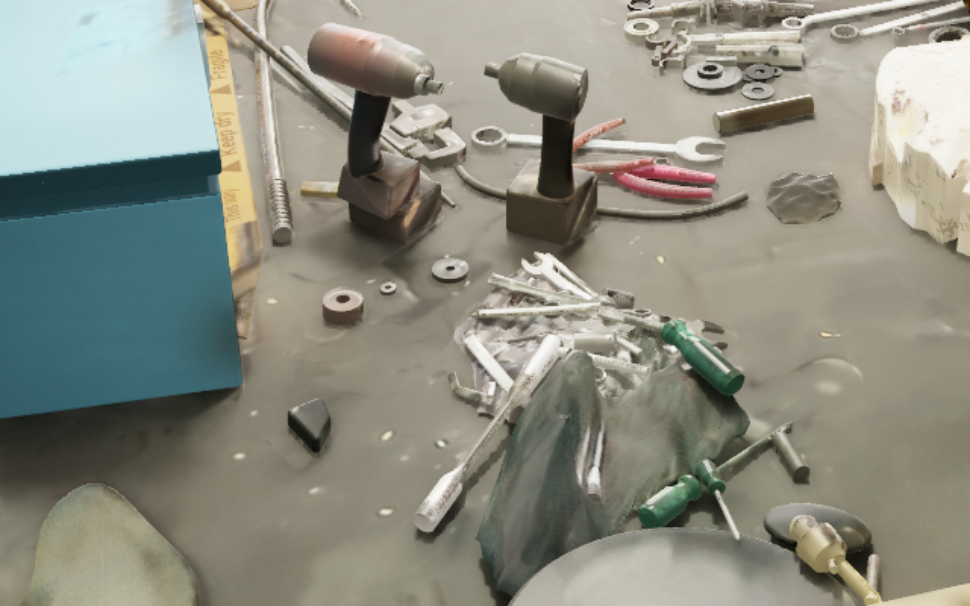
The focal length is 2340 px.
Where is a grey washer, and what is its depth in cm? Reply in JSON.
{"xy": [456, 274], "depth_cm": 306.4}
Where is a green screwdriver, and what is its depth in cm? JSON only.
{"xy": [649, 517], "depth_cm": 263.6}
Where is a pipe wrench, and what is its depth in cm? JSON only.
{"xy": [409, 144], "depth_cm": 330.9}
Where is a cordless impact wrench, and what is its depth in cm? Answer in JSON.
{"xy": [388, 199], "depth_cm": 309.7}
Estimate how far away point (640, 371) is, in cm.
279.6
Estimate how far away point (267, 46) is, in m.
3.517
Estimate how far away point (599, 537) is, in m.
2.627
